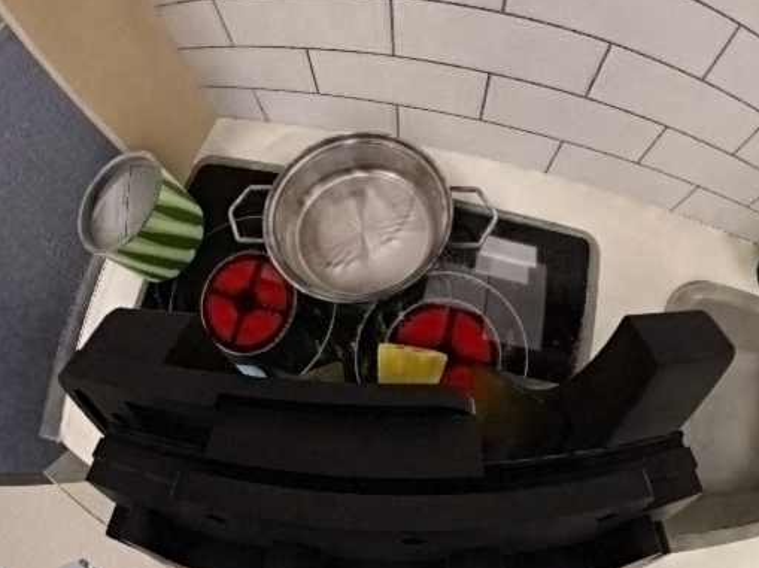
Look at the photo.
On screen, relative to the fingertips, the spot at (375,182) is higher.
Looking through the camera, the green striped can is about 16.7 cm away.
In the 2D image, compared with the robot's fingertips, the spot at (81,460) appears lower.
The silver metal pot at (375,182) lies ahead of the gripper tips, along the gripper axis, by 10.7 cm.
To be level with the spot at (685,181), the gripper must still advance 7.9 cm.
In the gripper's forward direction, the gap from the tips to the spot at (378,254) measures 6.9 cm.
